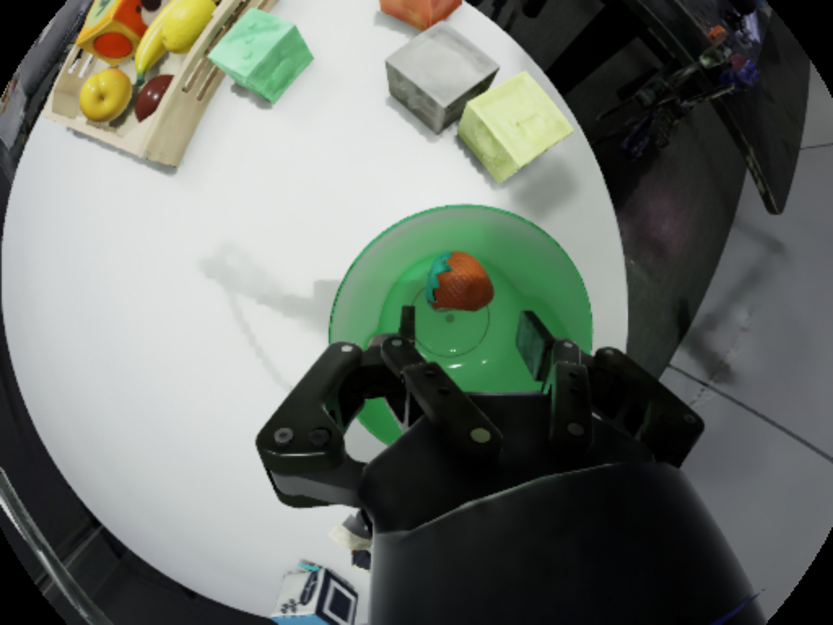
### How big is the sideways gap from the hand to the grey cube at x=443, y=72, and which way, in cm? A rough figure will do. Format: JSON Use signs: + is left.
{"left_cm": 1}

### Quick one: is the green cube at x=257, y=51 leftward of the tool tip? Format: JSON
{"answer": true}

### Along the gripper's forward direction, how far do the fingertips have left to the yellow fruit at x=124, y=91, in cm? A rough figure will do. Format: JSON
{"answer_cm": 9}

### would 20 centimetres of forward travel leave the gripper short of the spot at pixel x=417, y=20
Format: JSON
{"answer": false}

